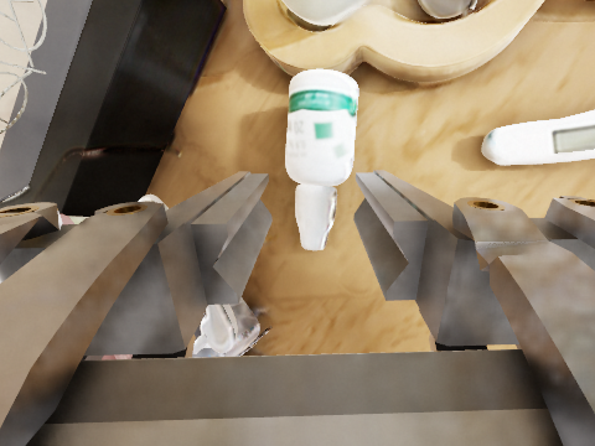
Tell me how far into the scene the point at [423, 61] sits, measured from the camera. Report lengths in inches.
Close to 4.1 in.
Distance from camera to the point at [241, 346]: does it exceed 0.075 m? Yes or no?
Yes
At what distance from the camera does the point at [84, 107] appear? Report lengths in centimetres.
Looks like 13.0 cm.
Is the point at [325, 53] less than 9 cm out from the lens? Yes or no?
No
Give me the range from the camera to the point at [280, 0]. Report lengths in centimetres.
Approximately 12.7 cm.
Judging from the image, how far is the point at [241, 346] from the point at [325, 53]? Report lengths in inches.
They're about 5.6 in apart.
